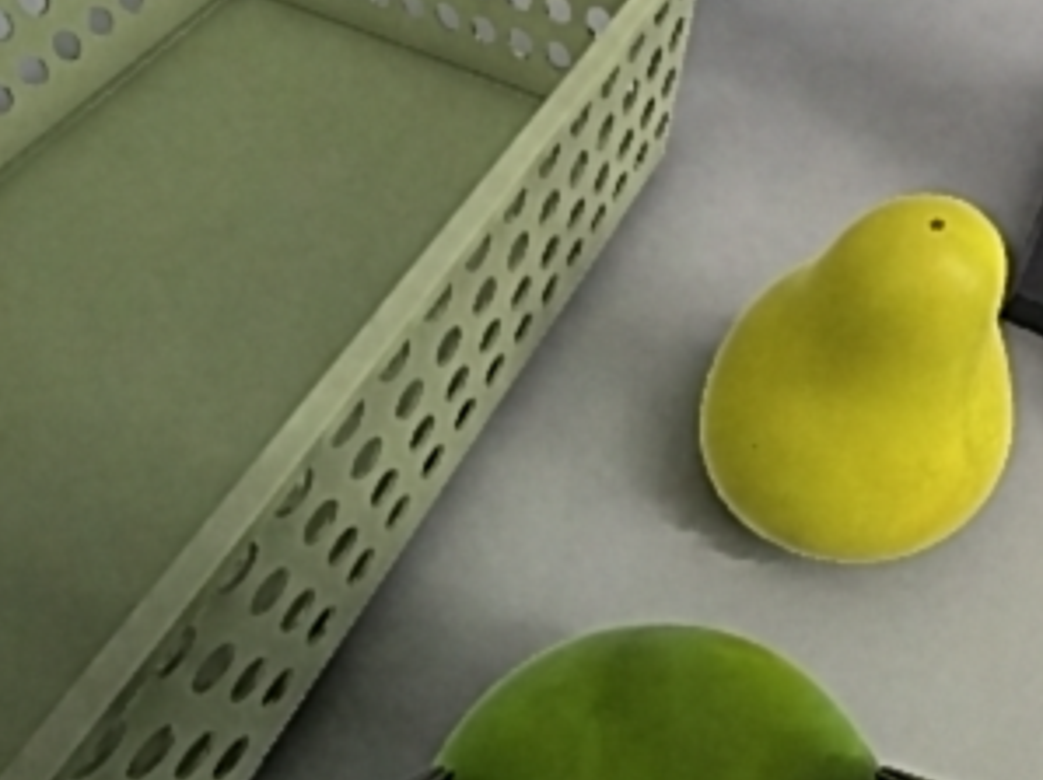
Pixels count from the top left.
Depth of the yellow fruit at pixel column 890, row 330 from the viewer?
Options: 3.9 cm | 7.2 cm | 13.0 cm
13.0 cm
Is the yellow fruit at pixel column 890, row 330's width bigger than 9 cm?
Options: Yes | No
No
